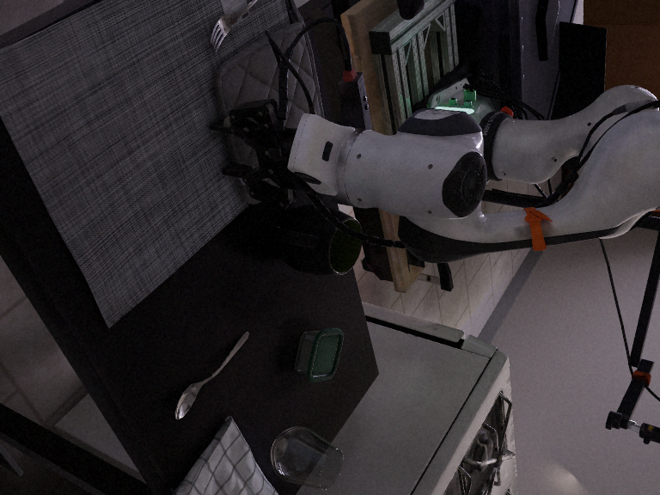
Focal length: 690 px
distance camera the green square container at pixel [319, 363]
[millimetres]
1160 mm

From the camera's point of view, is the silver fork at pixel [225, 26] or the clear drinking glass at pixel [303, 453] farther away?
the clear drinking glass

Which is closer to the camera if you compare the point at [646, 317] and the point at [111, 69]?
the point at [111, 69]

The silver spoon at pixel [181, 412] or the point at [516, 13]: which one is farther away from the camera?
the point at [516, 13]

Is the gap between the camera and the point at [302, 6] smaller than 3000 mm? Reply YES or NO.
YES

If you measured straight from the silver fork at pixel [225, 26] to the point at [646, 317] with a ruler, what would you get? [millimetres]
1075 mm

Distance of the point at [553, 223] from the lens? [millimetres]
803 mm

